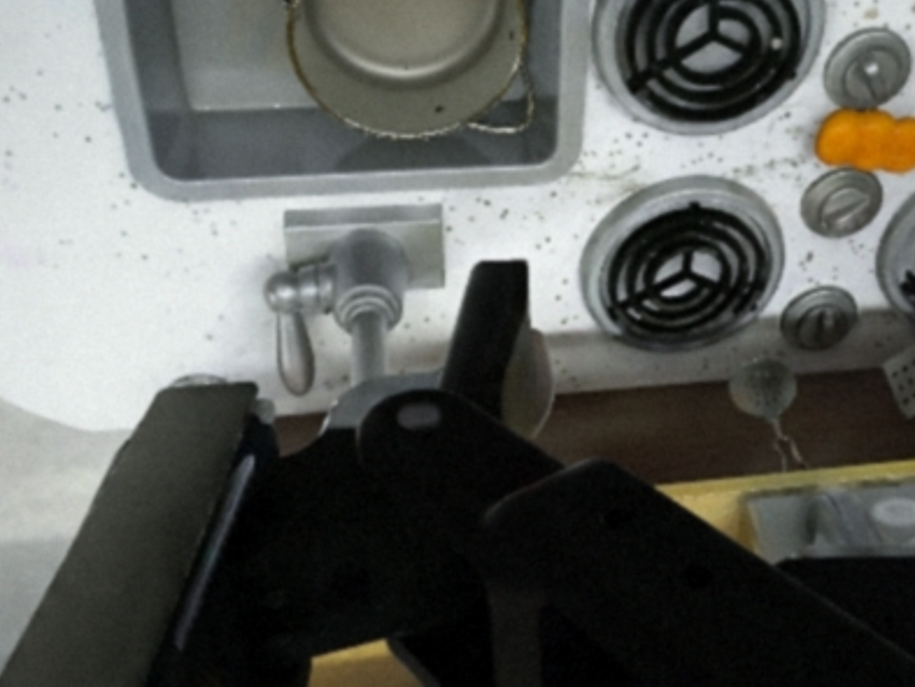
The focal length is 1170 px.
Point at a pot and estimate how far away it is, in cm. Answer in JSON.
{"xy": [359, 45], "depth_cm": 70.6}
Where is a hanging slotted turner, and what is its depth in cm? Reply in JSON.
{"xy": [911, 373], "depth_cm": 74.5}
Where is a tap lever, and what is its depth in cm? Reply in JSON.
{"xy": [292, 364], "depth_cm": 67.4}
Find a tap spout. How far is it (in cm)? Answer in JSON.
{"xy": [371, 364], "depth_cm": 60.7}
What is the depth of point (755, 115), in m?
0.694
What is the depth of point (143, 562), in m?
0.087
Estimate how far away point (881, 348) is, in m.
0.838
